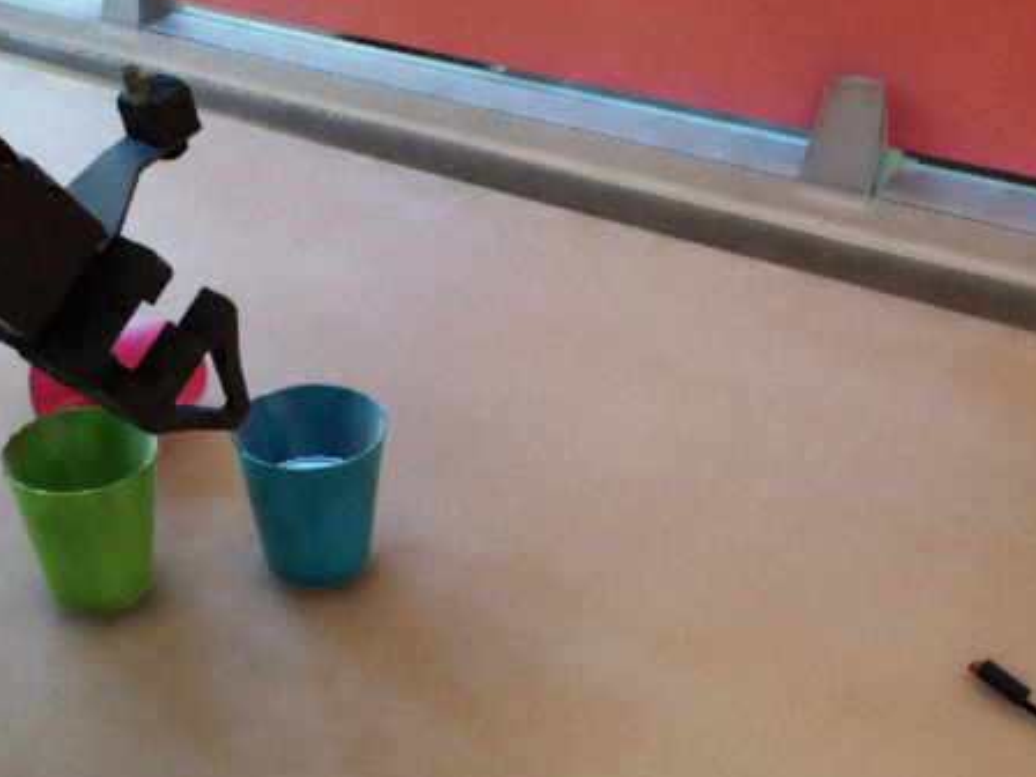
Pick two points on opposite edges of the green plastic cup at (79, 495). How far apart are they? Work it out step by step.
Real size ~ 10.5 cm
Edge pixels: (79, 407), (79, 612)
Size in pixels = 612 - 407 = 205 px
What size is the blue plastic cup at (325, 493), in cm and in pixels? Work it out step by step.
Real size ~ 10.4 cm
Edge pixels: (297, 386), (349, 579)
Size in pixels = sqrt((349 - 297)**2 + (579 - 386)**2) = 200 px
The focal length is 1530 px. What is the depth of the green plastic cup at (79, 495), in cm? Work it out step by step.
Distance from the camera = focal length * real size / size in pixels = 1530 * 10.5 / 205 = 78.4 cm
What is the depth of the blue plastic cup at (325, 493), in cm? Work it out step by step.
Distance from the camera = focal length * real size / size in pixels = 1530 * 10.4 / 200 = 79.6 cm
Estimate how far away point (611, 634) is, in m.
0.75
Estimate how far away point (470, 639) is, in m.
0.75
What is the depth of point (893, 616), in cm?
74.7
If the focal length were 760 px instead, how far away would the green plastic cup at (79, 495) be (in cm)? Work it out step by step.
Distance from the camera = focal length * real size / size in pixels = 760 * 10.5 / 205 = 38.9 cm
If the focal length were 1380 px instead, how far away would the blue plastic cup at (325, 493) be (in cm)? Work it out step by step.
Distance from the camera = focal length * real size / size in pixels = 1380 * 10.4 / 200 = 71.8 cm
